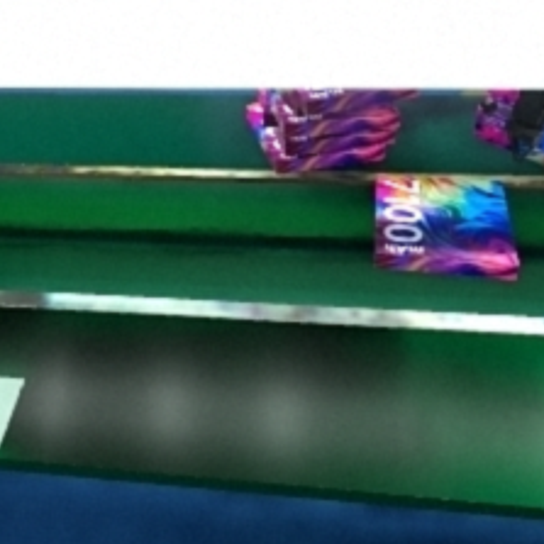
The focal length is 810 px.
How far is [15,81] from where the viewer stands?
4.094 ft

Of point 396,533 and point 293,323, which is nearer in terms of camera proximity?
point 293,323

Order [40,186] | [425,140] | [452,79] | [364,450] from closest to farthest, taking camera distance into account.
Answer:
[452,79] → [364,450] → [40,186] → [425,140]

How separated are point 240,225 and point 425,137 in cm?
55.8

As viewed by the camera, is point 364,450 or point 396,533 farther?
point 396,533

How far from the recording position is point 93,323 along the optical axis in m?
1.507

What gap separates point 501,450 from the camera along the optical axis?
4.345 ft

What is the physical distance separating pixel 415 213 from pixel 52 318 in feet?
2.540

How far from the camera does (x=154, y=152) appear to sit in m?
1.971

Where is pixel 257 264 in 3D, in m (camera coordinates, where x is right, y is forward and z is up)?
(-0.031, 1.666, 0.017)

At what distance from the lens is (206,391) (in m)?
1.390

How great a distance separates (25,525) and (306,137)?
3.833 ft

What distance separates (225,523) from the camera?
2060mm

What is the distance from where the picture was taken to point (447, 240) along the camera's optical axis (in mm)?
1676

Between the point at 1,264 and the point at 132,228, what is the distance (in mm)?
294

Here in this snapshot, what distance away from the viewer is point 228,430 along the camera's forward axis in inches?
52.40

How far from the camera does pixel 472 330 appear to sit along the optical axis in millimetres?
1514

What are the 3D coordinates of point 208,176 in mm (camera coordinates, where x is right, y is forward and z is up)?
(-147, 1892, 223)

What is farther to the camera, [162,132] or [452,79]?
[162,132]

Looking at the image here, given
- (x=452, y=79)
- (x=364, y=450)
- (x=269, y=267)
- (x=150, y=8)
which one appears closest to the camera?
(x=452, y=79)

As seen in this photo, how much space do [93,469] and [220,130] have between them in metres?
1.036

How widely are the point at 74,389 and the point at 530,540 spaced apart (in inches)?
47.71

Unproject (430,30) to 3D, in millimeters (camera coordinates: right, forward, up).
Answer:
(261, 1356, 400)
